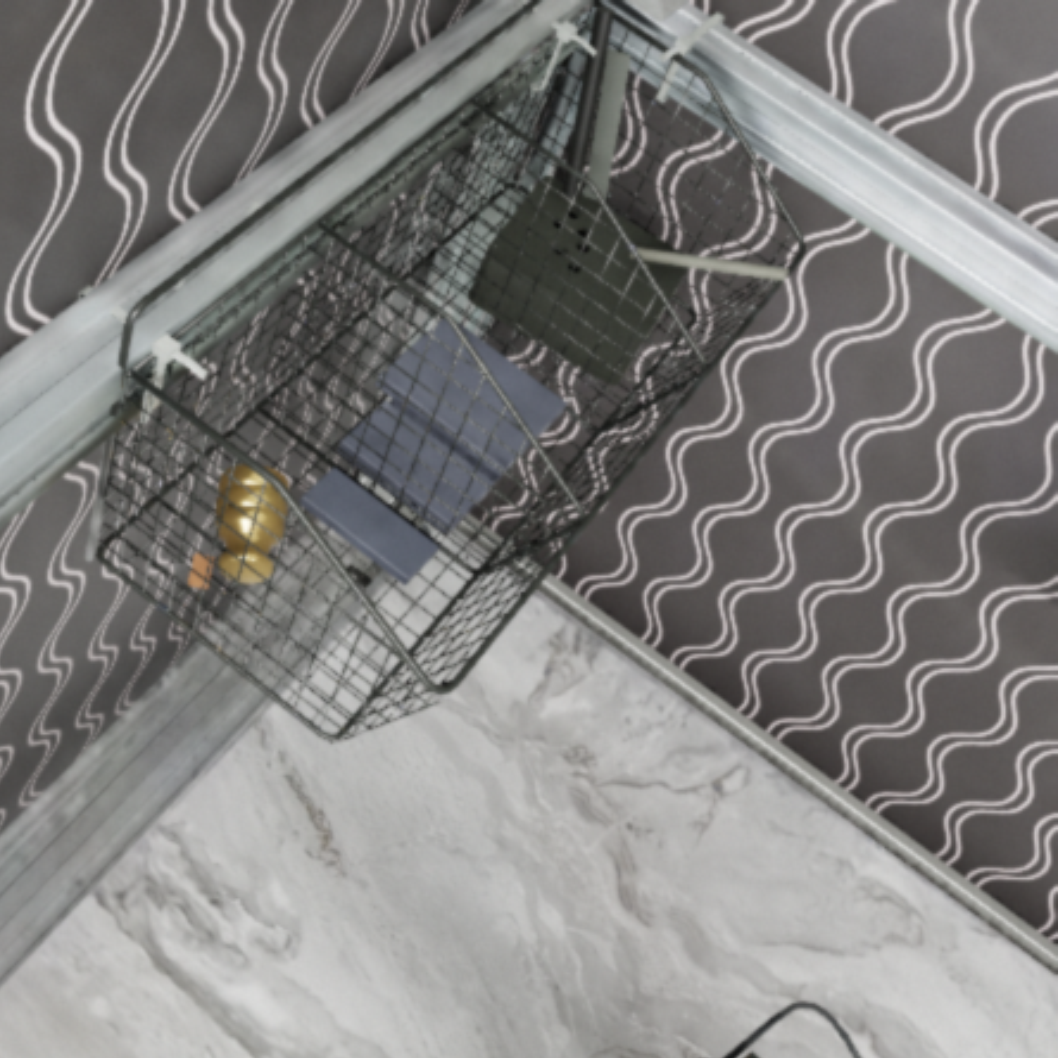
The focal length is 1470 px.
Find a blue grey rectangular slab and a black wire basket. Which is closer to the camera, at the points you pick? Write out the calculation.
Blue grey rectangular slab: at (357, 519), depth ~ 62.0 cm
Black wire basket: at (169, 343), depth ~ 49.4 cm
Depths: 49.4 < 62.0
Answer: black wire basket
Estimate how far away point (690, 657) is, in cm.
101.0
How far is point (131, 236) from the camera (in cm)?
50.8
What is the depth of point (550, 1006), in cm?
83.2
